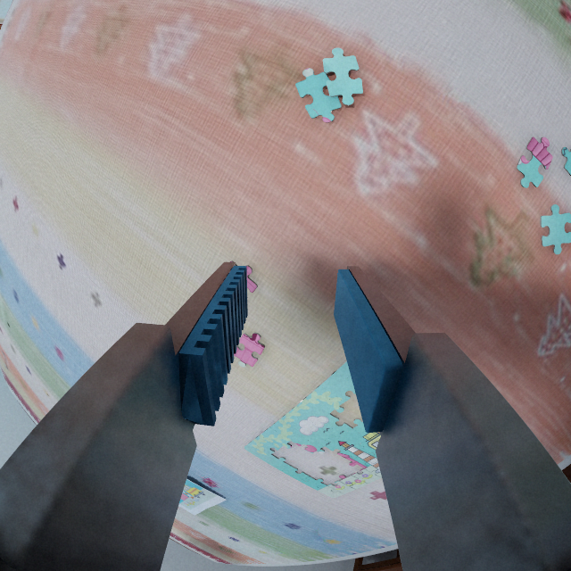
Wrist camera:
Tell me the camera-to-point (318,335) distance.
Approx. 154 mm.
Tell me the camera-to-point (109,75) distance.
Approx. 130 mm.
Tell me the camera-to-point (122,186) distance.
Approx. 156 mm.
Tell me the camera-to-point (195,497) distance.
Approx. 299 mm.
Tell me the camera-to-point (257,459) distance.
Approx. 216 mm.
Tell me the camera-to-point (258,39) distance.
Approx. 104 mm.
